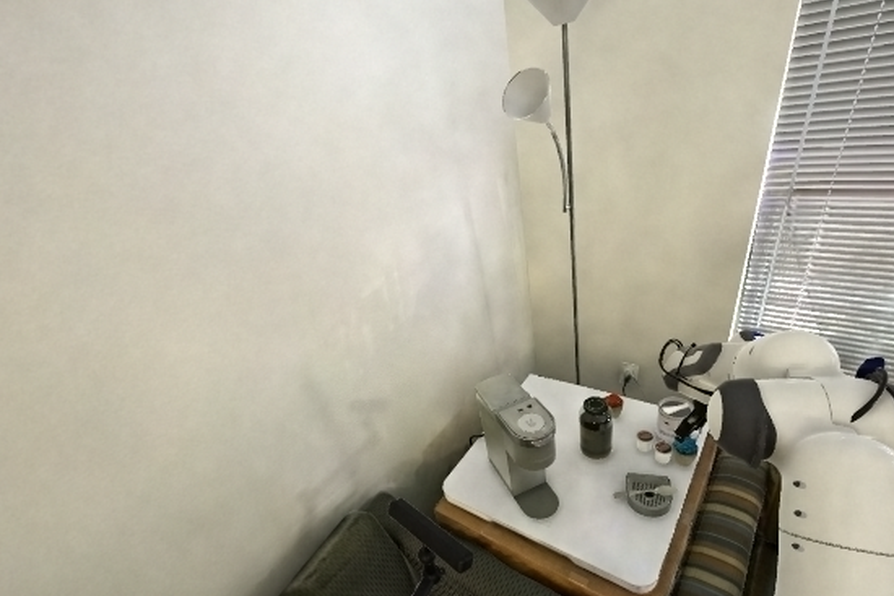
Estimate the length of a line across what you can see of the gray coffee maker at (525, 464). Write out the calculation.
True size ≈ 39.4 cm
Opposite edges: (509, 373), (536, 519)
Size in the image = √((536 - 509)² + (519 - 373)²) = 148 px
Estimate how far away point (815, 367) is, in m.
0.580
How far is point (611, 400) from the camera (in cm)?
140.9
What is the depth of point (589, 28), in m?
1.323
